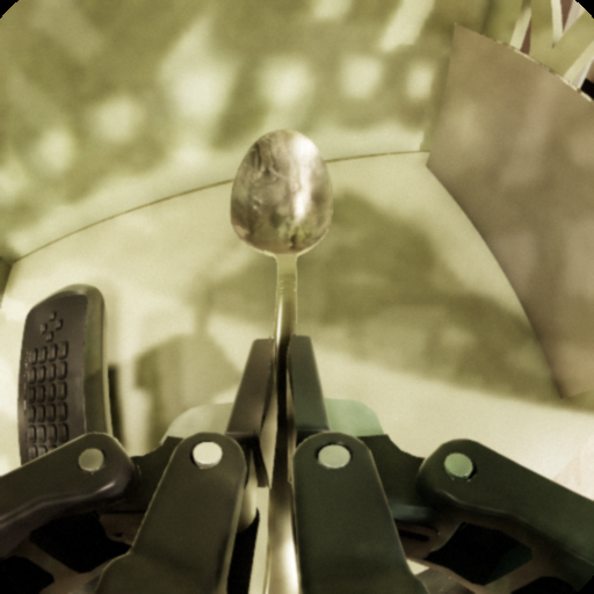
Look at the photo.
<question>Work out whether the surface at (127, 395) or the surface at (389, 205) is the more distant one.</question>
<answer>The surface at (389, 205).</answer>
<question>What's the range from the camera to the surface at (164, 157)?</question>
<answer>13.5 cm.</answer>
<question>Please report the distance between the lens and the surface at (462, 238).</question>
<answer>14.2 cm.</answer>
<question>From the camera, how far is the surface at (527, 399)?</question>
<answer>9.7 cm.</answer>
